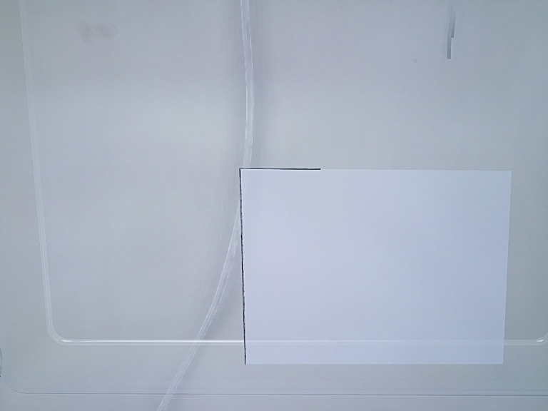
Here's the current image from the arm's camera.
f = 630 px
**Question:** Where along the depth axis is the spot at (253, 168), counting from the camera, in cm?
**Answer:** Around 7.1 centimeters.

